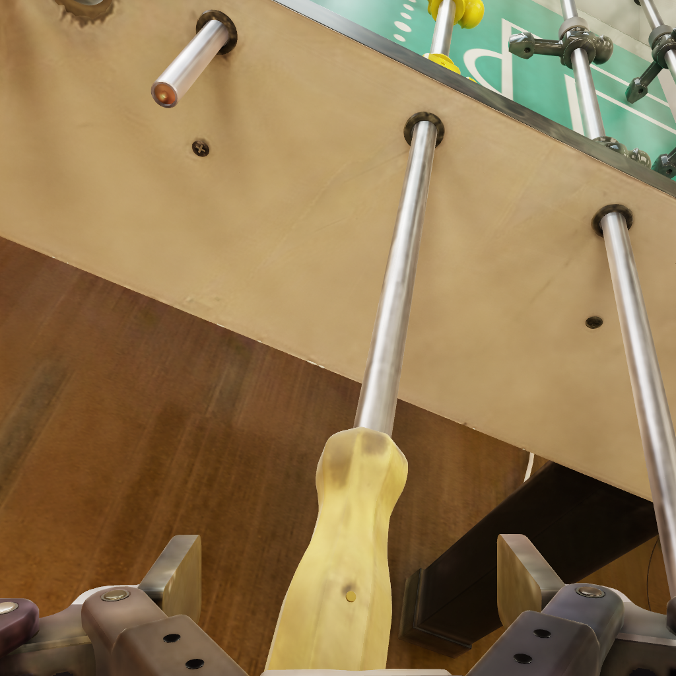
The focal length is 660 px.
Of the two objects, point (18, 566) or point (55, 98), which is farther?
point (18, 566)

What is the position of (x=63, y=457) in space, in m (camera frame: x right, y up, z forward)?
(-0.443, -0.192, 1.069)

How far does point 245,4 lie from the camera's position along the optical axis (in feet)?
1.349

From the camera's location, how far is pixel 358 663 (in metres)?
0.189

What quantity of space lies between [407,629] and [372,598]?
95.0cm

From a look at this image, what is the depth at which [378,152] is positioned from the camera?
46.5 centimetres

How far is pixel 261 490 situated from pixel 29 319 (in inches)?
20.64

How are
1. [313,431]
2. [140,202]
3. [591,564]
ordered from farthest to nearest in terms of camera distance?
[313,431]
[591,564]
[140,202]

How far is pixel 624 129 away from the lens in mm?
813

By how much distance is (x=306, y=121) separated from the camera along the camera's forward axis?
1.505 feet

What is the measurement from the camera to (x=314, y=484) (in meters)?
1.214

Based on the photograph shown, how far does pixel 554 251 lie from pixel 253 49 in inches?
10.12

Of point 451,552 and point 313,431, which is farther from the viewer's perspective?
point 313,431

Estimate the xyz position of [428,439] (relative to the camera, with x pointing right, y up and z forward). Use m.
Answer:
(0.190, -0.212, 1.388)

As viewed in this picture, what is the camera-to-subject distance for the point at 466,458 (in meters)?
1.394

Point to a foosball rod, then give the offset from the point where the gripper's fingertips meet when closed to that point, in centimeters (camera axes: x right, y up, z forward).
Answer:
(665, 47), offset (39.9, 41.8, 63.6)

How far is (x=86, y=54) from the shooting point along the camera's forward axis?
0.453m

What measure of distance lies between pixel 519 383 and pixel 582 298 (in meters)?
0.111
